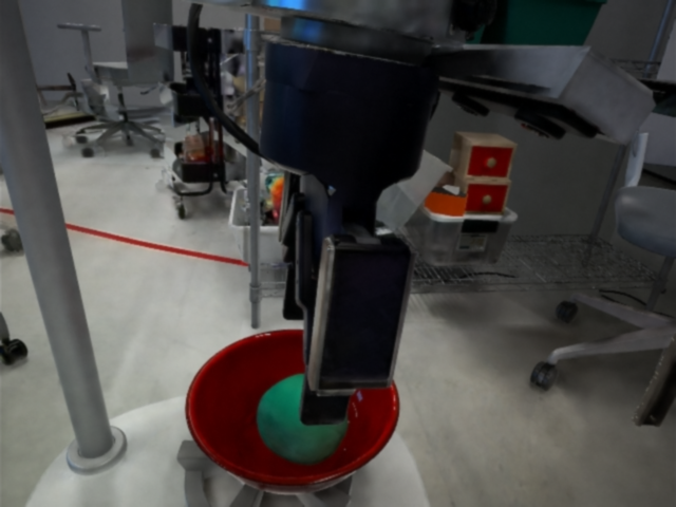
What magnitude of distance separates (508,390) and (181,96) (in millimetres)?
1562

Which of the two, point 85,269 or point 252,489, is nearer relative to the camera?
point 252,489

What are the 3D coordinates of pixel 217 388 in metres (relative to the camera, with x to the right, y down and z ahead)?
(-0.099, 0.110, 0.365)

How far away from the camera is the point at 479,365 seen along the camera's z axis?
3.923ft

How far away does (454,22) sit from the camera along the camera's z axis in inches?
6.15

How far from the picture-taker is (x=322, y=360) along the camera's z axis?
16.4 centimetres

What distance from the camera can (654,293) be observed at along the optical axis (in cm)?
147.7

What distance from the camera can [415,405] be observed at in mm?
1049

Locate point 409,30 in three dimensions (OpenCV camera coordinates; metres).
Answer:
(0.024, -0.074, 0.149)

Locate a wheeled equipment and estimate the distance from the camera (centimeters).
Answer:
(196, 154), 202.2 centimeters

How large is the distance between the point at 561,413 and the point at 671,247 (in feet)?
1.48

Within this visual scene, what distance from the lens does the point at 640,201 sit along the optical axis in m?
1.06

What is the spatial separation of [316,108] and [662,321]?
1.30m

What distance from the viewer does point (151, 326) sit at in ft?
4.10

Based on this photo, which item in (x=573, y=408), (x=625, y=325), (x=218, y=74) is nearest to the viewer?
(x=573, y=408)

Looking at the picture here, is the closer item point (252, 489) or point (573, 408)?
point (252, 489)

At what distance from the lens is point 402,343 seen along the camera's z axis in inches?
49.63

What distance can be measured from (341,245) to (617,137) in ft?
0.36
